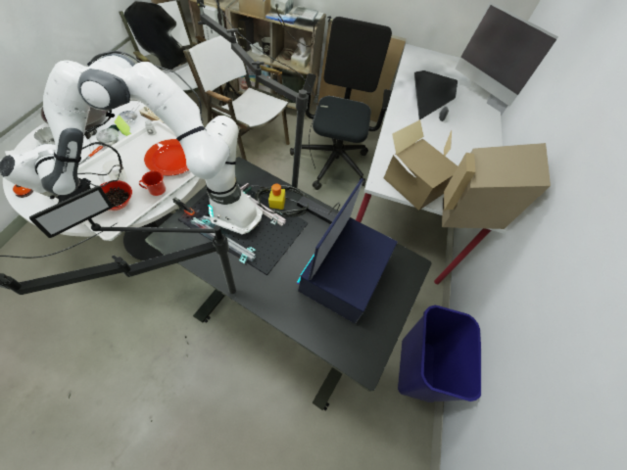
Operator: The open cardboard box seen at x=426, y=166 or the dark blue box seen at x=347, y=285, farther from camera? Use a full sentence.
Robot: For the open cardboard box seen at x=426, y=166 versus the dark blue box seen at x=347, y=285, the deeper object is the open cardboard box.
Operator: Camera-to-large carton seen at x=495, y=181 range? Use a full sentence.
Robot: From where the picture was taken, the large carton seen at x=495, y=181 is about 133 centimeters away.
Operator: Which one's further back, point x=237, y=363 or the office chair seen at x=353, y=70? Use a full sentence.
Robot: Of point x=237, y=363 and the office chair seen at x=353, y=70, the one sitting further away is the office chair seen at x=353, y=70.
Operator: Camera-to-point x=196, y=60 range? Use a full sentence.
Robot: The camera is separated from point x=196, y=60 by 224 centimeters.
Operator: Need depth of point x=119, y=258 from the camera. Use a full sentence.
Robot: The distance from the camera to point x=119, y=258 is 81 centimeters.
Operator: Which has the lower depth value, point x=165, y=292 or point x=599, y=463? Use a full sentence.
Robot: For point x=165, y=292 versus point x=599, y=463, closer to the camera is point x=599, y=463.
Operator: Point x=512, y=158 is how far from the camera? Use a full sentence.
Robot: The range from the camera to point x=512, y=158 is 137 centimeters.
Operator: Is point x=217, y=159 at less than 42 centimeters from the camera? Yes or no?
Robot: no
